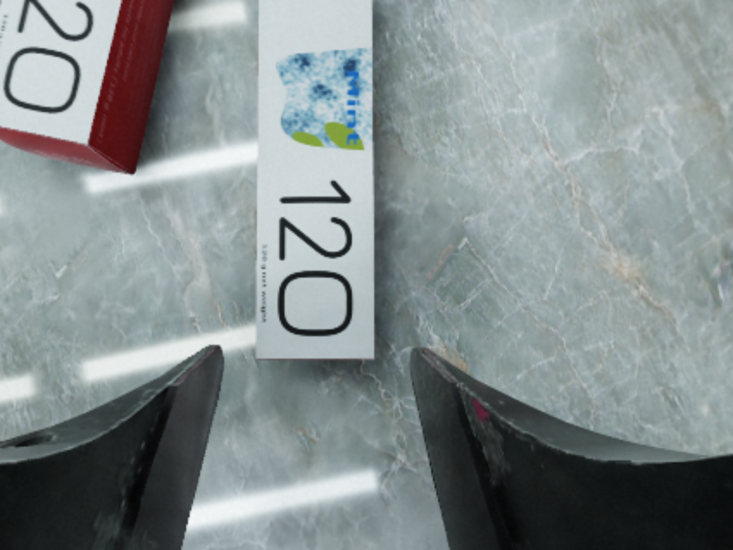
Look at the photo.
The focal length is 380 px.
Question: Tell me the distance between the camera and pixel (x=11, y=38). Report lengths in cm. Roughly is fine.
Answer: approximately 15 cm

Question: Identify whether pixel (x=11, y=38) is left or right of the gripper in the image.
Answer: left

